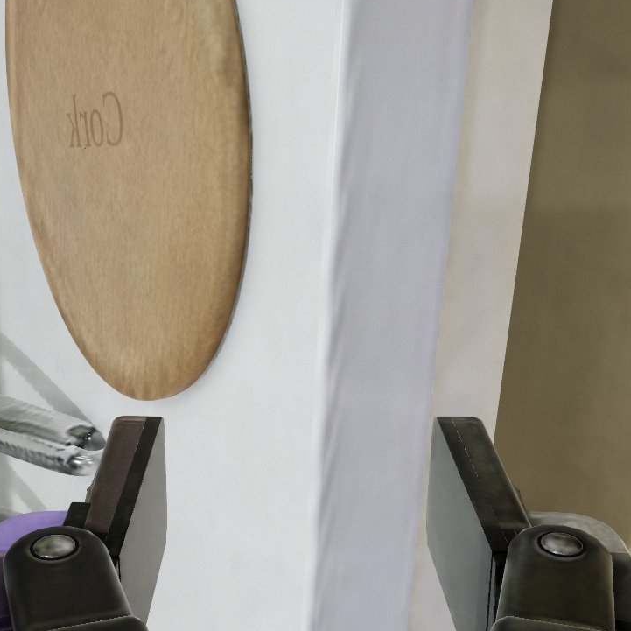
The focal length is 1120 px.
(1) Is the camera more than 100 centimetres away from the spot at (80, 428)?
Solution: no
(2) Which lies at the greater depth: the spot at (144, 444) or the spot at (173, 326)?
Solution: spot at (173, 326)
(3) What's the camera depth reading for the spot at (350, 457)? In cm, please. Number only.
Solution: 29.7
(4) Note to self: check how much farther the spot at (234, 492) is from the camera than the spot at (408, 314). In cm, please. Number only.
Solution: 4.6
